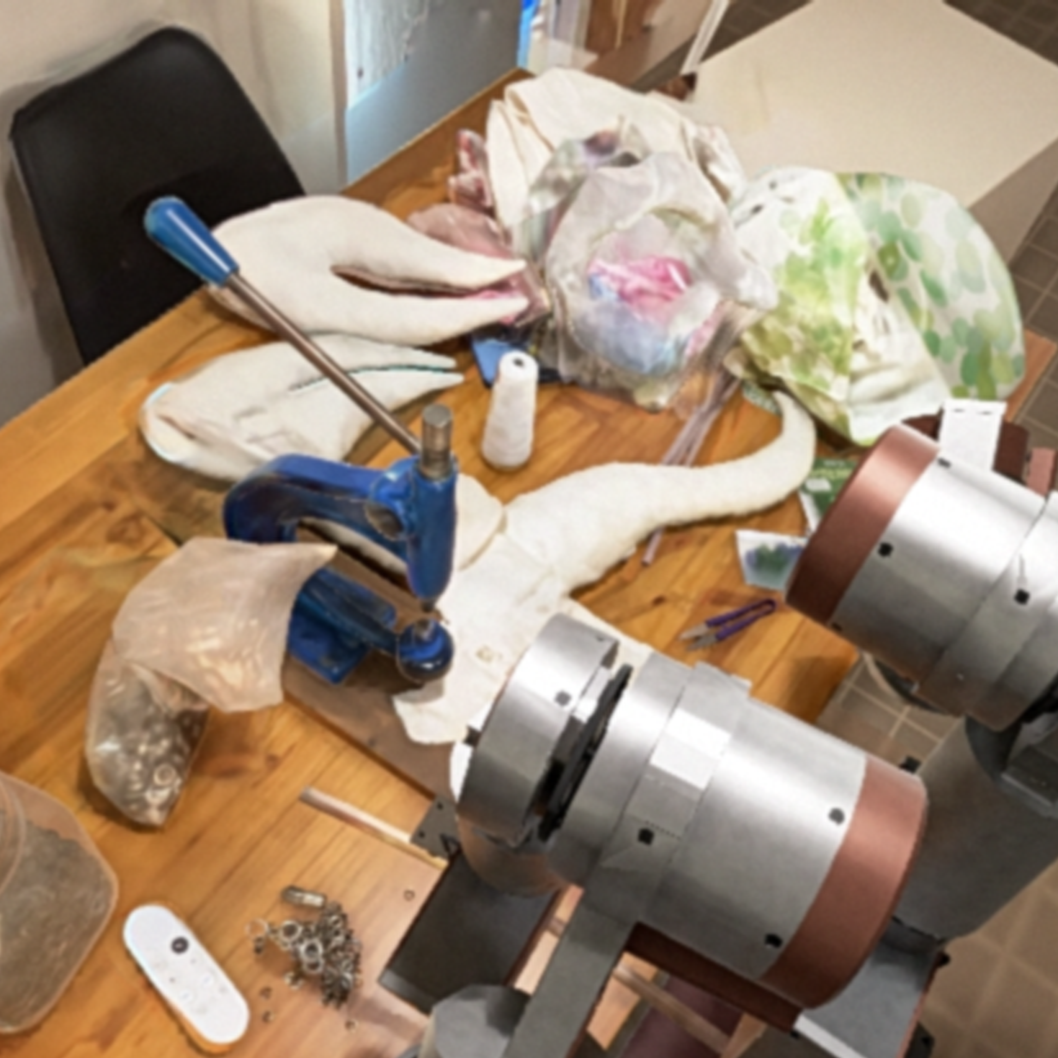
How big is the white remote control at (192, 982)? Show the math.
Real size ≈ 12.2 cm
Edge pixels: (139, 908), (236, 1044)
Apparent size = √((236 − 139)² + (1044 − 908)²) = 167 px
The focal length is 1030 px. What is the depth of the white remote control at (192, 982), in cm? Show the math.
Distance from the camera = focal length × real size / apparent size = 1030 × 12.2 / 167 = 75.2 cm
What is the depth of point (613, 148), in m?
1.119
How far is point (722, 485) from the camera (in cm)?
100.0
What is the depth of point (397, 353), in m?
1.045
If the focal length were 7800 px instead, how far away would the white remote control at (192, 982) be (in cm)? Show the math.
Distance from the camera = focal length × real size / apparent size = 7800 × 12.2 / 167 = 569.8 cm
